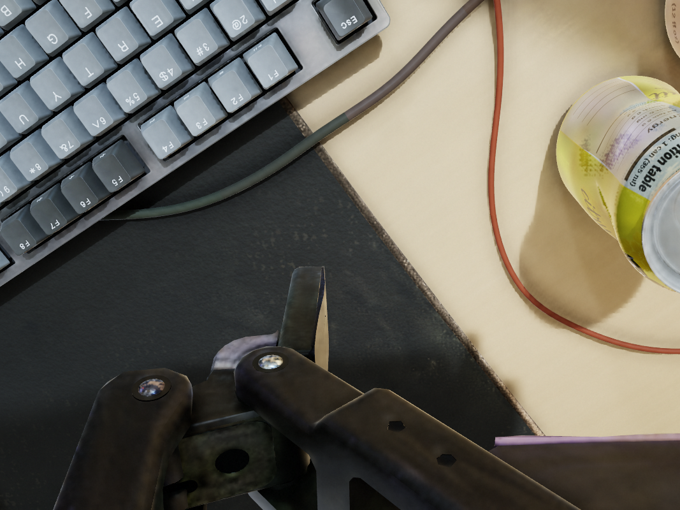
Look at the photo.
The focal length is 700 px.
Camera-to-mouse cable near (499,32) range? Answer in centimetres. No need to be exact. 31 cm
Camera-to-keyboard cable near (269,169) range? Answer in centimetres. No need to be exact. 34 cm
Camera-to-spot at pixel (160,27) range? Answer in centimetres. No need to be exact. 29 cm
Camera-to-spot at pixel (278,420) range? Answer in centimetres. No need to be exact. 11 cm
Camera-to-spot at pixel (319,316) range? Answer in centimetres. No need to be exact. 14 cm
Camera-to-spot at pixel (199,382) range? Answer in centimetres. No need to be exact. 40 cm
